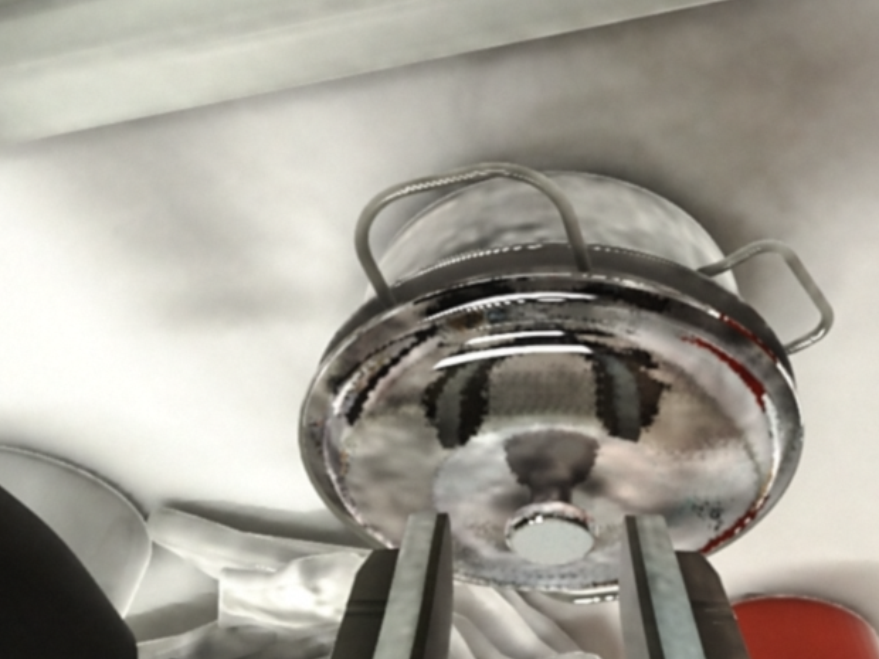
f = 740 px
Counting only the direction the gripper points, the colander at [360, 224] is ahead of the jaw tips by 9 mm.
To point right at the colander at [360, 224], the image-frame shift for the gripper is up.
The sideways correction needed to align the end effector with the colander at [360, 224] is 28 mm to the left.
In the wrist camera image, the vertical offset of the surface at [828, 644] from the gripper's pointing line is 112 mm down.
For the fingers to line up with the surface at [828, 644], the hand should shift 101 mm to the right.
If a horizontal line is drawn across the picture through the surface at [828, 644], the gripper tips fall above it.
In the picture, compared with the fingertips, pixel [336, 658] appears lower.
